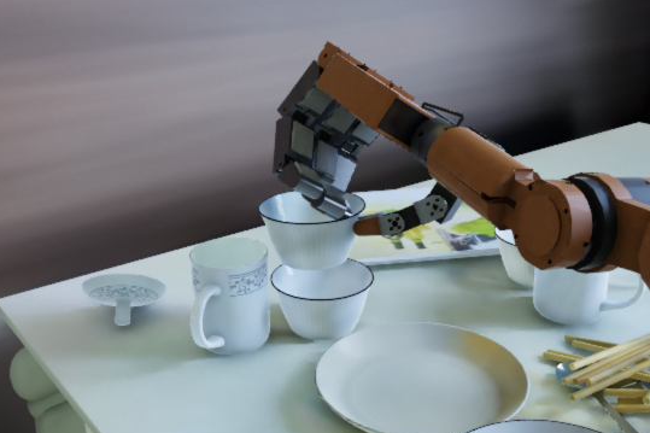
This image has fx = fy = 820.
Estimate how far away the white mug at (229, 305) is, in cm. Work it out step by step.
True size ≈ 12.5 cm
Edges: (228, 237), (230, 354)
Size in the image = √((230 - 228)² + (354 - 237)²) = 117 px
Distance from the camera = focal length · true size / size in the image = 820 · 12.5 / 117 = 87.6 cm
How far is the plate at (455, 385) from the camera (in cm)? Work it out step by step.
True size ≈ 19.3 cm
Edges: (316, 383), (529, 383)
Size in the image = 529 - 316 = 213 px
Distance from the camera = focal length · true size / size in the image = 820 · 19.3 / 213 = 74.3 cm
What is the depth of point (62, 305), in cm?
96.0
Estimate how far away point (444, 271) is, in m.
1.024
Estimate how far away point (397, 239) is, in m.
1.119
